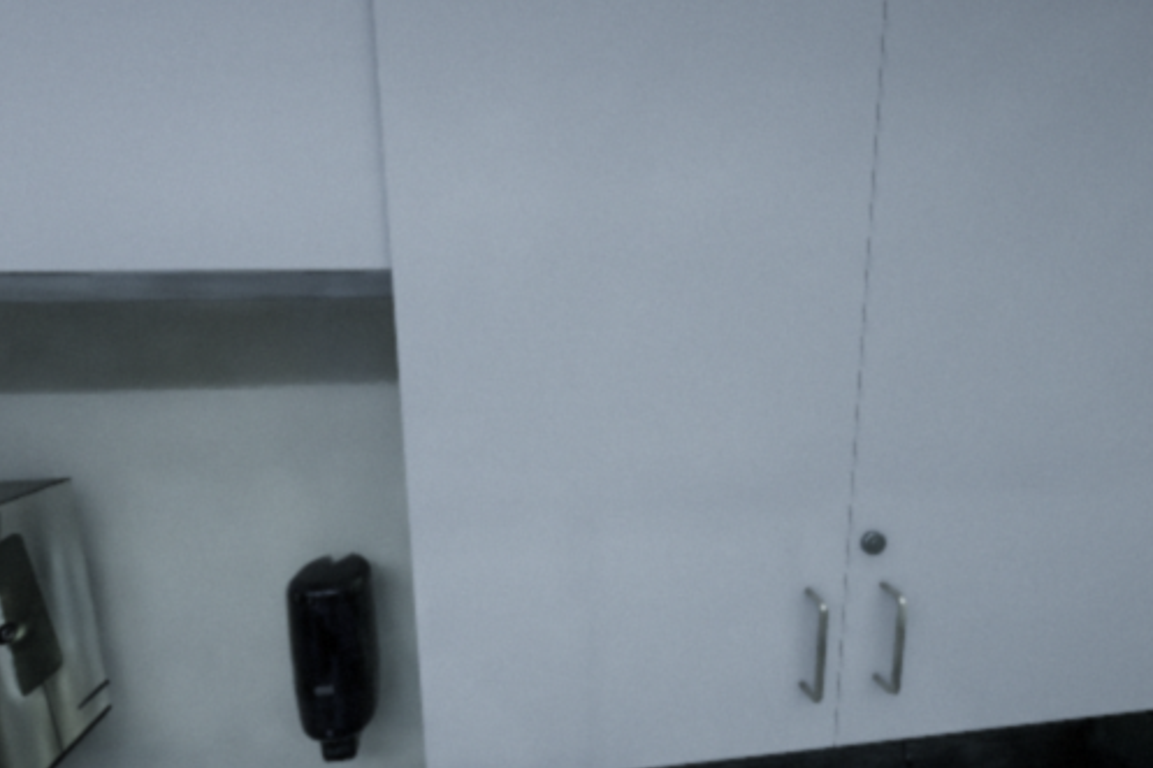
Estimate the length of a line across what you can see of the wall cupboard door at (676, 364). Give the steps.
Real size ≈ 41.3 cm
Edge pixels: (399, 364), (860, 364)
Size in the image = 860 - 399 = 461 px
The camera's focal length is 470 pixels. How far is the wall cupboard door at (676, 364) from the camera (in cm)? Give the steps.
Distance = focal length · real size / size in the image = 470 · 41.3 / 461 = 42.1 cm
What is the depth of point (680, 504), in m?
0.44
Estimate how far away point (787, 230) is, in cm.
41.3
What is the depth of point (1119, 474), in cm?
48.4
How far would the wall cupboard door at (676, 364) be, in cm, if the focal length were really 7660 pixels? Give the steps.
Distance = focal length · real size / size in the image = 7660 · 41.3 / 461 = 686.2 cm
